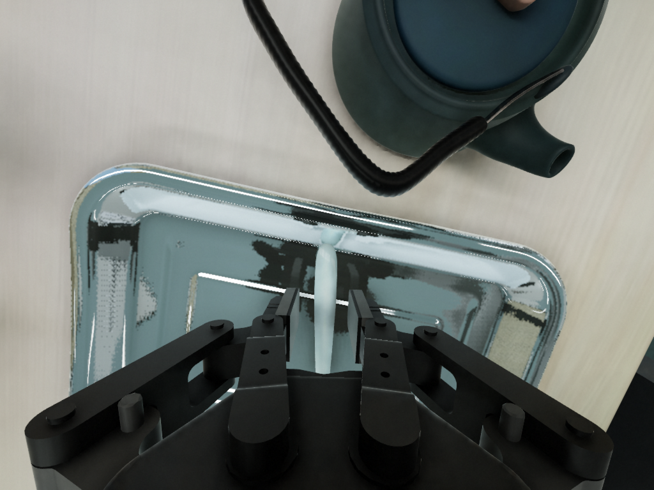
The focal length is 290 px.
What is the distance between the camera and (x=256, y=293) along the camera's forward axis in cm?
16.4

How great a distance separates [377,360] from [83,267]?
151 mm

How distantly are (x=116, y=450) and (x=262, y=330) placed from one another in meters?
0.050

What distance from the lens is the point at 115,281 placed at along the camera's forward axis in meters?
0.155

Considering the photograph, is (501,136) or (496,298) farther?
(496,298)

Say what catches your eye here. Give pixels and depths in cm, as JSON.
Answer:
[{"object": "dark teapot", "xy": [380, 51], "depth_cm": 9.3}, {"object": "white spoon", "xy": [329, 264], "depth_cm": 15.5}]

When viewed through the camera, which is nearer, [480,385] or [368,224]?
[480,385]

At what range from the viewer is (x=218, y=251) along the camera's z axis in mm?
160

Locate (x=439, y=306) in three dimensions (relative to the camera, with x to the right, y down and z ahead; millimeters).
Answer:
(66, 36, 168)

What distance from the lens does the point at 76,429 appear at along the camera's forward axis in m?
0.063

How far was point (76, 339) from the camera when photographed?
152 millimetres

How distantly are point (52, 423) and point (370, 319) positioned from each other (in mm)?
97

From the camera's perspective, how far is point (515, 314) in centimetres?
16.2

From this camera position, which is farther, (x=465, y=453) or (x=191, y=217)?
(x=191, y=217)

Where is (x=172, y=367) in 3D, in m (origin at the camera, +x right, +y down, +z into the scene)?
(-0.046, 0.036, 0.084)

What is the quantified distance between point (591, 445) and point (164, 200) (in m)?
0.174

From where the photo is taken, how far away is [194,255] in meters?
0.161

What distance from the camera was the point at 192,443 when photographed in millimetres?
61
